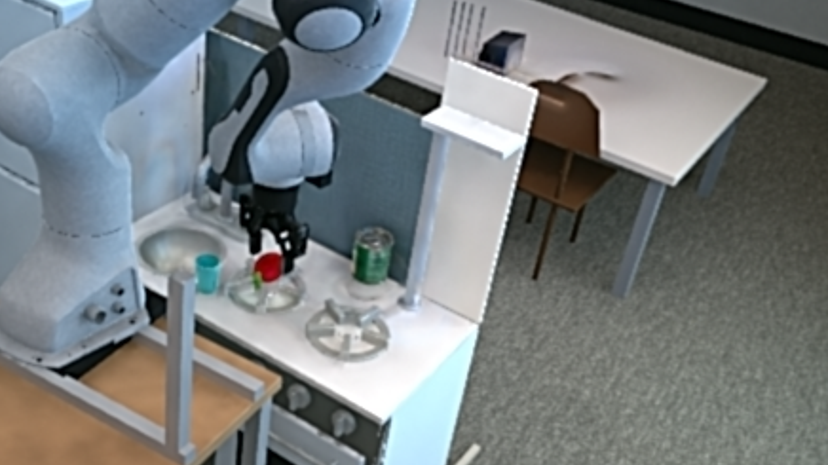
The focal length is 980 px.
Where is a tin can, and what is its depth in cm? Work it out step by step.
Pixel: (376, 247)
Opposite edges: (368, 284), (375, 227)
Apparent size = √((375 − 368)² + (284 − 227)²) = 57 px
Physical size ≈ 9.7 cm
Depth = focal length × physical size / apparent size = 980 × 9.7 / 57 = 166.8 cm
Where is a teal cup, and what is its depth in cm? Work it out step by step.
Pixel: (206, 262)
Opposite edges: (207, 254), (207, 293)
Apparent size = 293 − 254 = 39 px
Physical size ≈ 6.3 cm
Depth = focal length × physical size / apparent size = 980 × 6.3 / 39 = 158.3 cm
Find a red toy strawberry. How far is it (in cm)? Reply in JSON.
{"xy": [261, 274], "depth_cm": 158.0}
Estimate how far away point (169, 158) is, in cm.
173.2
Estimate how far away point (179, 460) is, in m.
1.132
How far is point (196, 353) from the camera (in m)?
1.269
